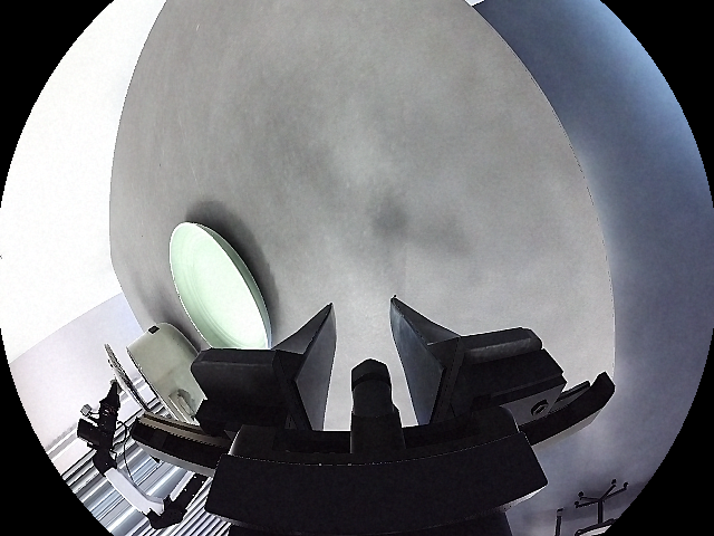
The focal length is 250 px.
- Depth to point (398, 290), please. Tell me briefly.
- Roughly 171 mm.
- Which is the more distant of the light green plate located at (214, 279) and point (425, 283)? Tell me briefly.
- Looks like the light green plate located at (214, 279).
- What's the depth of point (221, 245) in this frame? Tell me briefly.
- Estimated at 203 mm.
- Need depth of point (447, 185) from the camera. Tell me briefly.
- Around 131 mm.
- Which one is more in the foreground, point (408, 376) or point (271, 203)? Answer in a sentence.
- Point (408, 376) is closer to the camera.
- Find the depth of point (521, 131). Tell me briefly.
- Looks like 100 mm.
